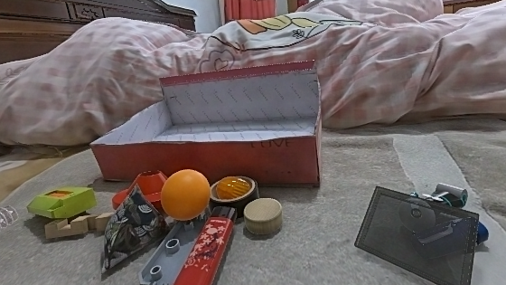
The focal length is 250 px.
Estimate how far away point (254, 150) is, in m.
0.254
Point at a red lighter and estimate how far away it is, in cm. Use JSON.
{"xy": [198, 281], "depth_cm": 14.0}
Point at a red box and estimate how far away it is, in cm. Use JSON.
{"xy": [260, 144], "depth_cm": 25.0}
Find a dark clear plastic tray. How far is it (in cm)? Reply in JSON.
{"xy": [441, 257], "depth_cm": 14.6}
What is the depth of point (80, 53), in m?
0.522
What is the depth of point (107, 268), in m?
0.173
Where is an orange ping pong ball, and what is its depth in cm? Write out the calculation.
Pixel: (182, 195)
Edges: (160, 194), (210, 194)
Apparent size = 210 - 160 = 50 px
Physical size ~ 4.0 cm
Distance = focal length * physical size / apparent size = 250 * 4.0 / 50 = 20.0 cm
